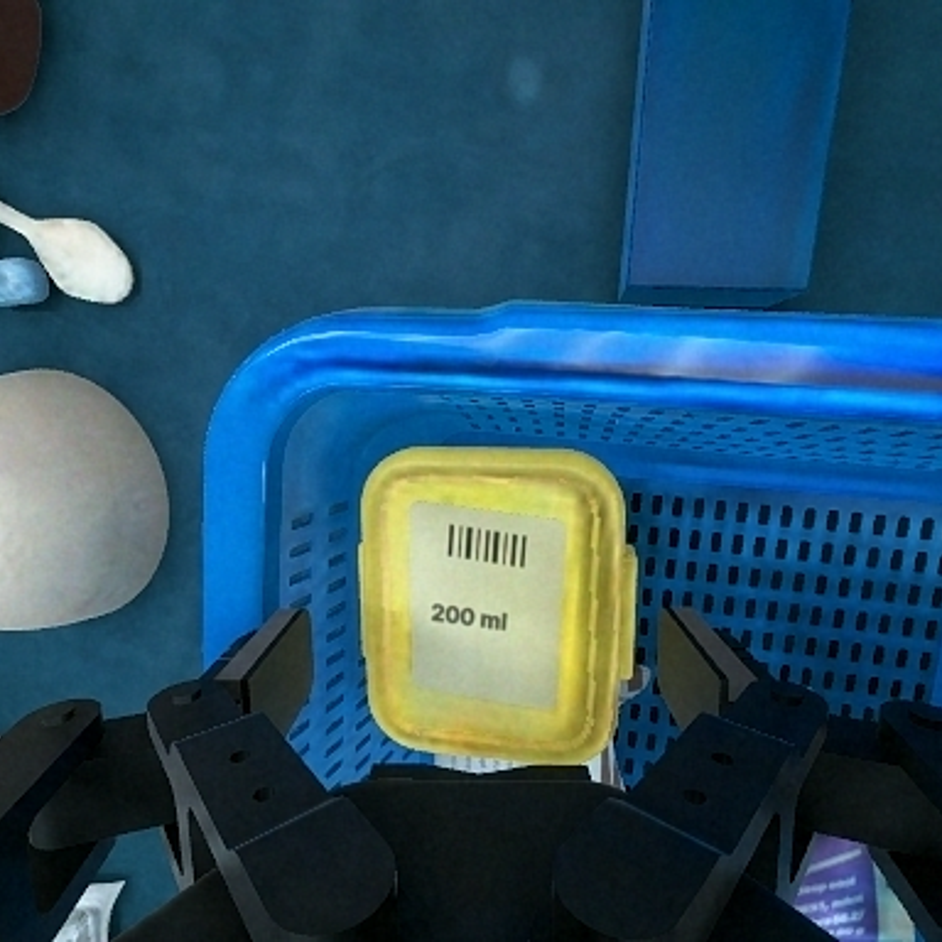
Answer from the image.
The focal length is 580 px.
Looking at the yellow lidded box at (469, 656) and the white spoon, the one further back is the white spoon.
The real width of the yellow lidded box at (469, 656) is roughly 7.7 cm.
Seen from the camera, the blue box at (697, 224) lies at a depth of 16.9 cm.
